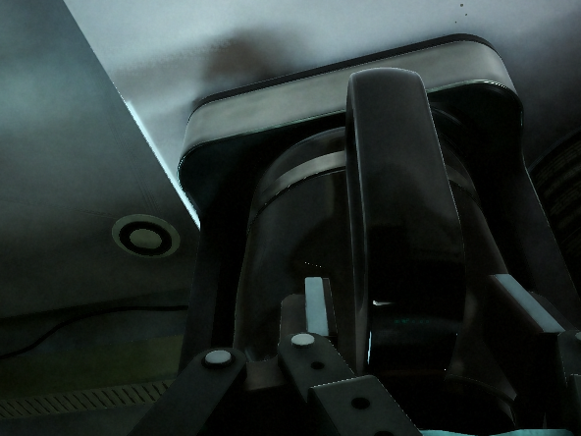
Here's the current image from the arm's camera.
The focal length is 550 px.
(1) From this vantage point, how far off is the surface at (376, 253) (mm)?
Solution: 170
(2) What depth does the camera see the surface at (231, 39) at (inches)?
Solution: 12.6
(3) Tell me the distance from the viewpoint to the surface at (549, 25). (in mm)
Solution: 311
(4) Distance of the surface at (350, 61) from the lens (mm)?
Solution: 323
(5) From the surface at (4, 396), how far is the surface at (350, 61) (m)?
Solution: 0.579
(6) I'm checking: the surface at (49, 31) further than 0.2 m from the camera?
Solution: Yes
